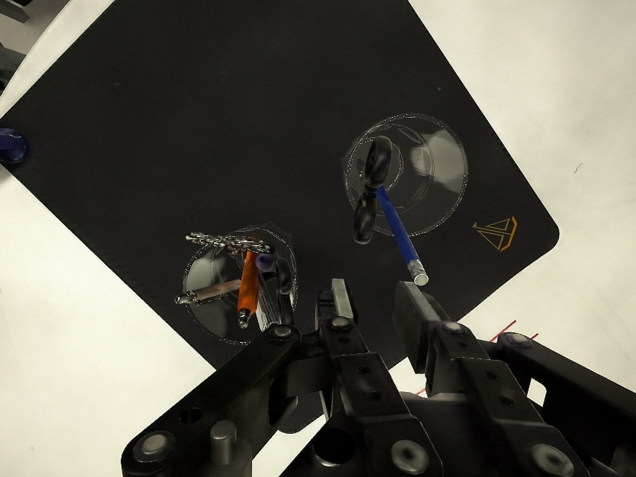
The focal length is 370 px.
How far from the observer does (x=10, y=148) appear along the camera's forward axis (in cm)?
31.9

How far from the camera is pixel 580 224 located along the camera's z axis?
37.8cm

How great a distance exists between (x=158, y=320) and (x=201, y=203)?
0.134 m

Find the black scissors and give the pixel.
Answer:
(279,267)

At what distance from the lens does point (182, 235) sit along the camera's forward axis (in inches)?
14.07

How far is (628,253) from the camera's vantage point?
389 mm

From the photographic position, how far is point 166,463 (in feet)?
0.222

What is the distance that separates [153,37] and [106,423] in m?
0.405

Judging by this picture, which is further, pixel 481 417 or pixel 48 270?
pixel 48 270

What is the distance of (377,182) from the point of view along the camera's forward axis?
0.625 ft

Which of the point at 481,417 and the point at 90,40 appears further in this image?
the point at 90,40

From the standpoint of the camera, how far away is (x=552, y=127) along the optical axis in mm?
352

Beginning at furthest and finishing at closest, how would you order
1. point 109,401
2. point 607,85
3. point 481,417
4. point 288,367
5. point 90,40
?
point 109,401
point 607,85
point 90,40
point 288,367
point 481,417

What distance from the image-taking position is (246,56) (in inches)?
12.62

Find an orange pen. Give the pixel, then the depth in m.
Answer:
(247,291), 0.252 m

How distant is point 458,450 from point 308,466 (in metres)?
0.031

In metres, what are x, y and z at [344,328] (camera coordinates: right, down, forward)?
(0.008, 0.028, 0.117)

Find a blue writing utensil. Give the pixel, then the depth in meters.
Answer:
(410,261), 0.201 meters

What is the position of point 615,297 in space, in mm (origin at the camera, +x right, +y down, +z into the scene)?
(319, 63, 401)

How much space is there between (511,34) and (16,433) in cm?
65.3

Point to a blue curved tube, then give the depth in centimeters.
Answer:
(13, 146), 31.9 centimeters
